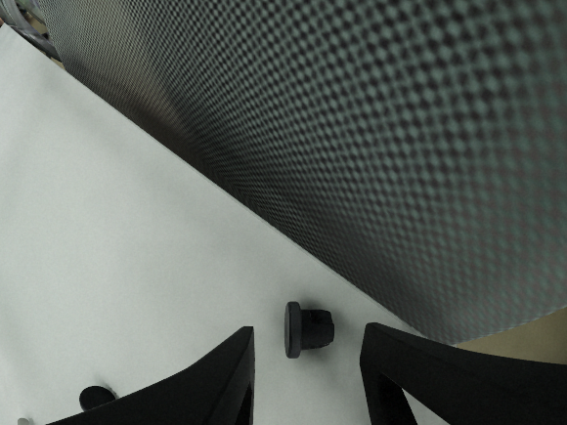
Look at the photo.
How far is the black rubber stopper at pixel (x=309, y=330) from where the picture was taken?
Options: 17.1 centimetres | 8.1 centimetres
8.1 centimetres
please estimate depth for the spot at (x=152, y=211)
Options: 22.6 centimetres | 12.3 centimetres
12.3 centimetres
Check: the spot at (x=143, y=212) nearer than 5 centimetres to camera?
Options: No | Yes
No
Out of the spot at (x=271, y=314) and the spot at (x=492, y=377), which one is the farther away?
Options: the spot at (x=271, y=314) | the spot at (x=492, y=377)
the spot at (x=271, y=314)
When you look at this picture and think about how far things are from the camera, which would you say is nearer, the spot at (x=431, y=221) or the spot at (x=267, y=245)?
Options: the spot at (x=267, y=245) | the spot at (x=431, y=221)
the spot at (x=431, y=221)
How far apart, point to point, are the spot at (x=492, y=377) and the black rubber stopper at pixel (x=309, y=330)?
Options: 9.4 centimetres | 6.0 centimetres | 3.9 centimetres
6.0 centimetres
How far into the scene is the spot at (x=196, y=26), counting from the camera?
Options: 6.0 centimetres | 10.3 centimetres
10.3 centimetres
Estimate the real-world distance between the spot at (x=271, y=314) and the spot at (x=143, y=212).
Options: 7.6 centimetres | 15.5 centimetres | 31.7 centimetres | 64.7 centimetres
7.6 centimetres
